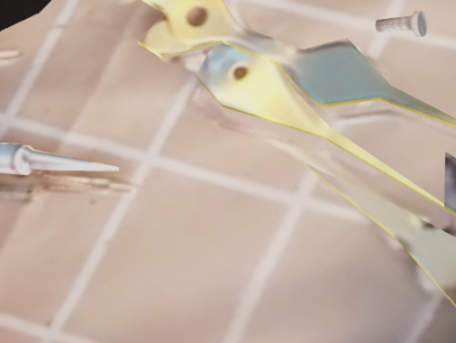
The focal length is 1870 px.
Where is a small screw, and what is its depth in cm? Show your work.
Location: (388, 25)
Endpoints: (376, 23), (426, 23)
Apparent size = 426 - 376 = 50 px
True size ≈ 1.2 cm
Distance = focal length · true size / apparent size = 1870 · 1.2 / 50 = 44.9 cm
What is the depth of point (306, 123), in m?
0.433
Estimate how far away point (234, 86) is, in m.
0.443
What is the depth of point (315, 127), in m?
0.432
